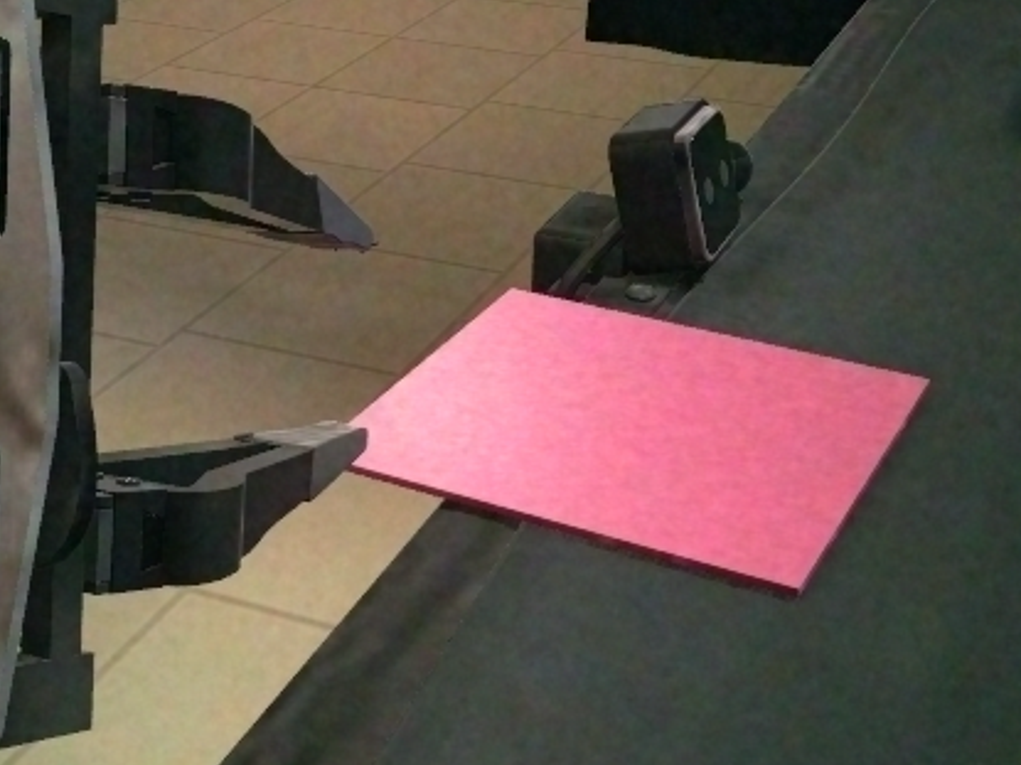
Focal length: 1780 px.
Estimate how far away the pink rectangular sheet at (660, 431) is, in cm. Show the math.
Actual span: about 13.0 cm
Opposite edges: (418, 364), (865, 489)
Span in the image = sqrt((865 - 418)^2 + (489 - 364)^2) = 464 px
Distance = focal length * actual span / span in the image = 1780 * 13.0 / 464 = 49.9 cm
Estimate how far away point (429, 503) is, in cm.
191.6
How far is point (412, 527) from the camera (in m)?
1.872
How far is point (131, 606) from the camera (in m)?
1.742
